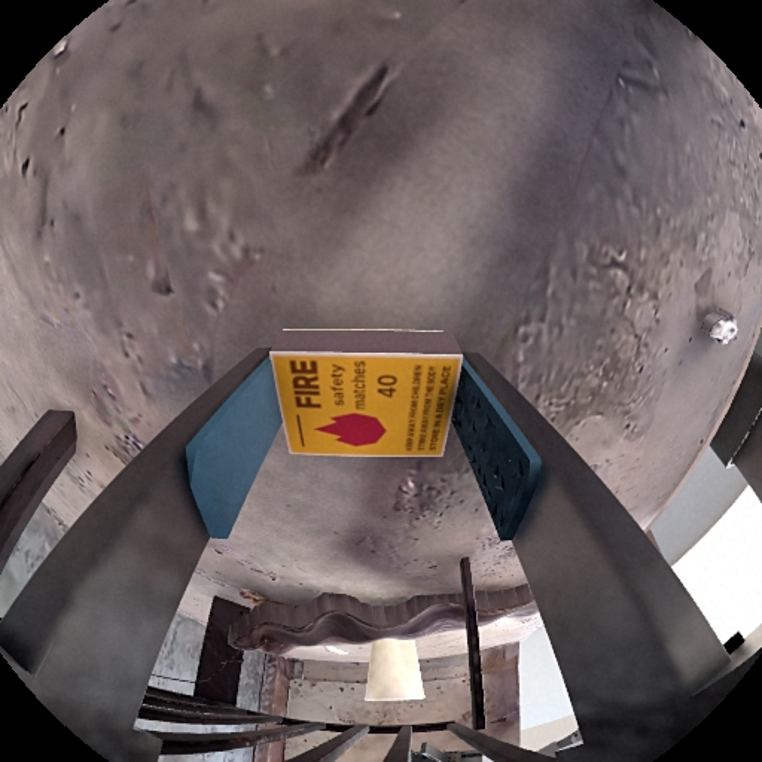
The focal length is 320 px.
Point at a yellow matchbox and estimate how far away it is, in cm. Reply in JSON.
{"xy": [331, 372], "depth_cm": 8.0}
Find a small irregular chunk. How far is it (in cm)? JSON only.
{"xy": [713, 323], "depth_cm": 9.5}
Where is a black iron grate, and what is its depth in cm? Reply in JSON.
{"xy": [221, 697], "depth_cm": 20.2}
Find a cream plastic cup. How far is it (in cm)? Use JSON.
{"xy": [404, 677], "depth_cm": 29.4}
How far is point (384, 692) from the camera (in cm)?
27.5
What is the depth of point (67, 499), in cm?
20.3
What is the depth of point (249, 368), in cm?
7.3
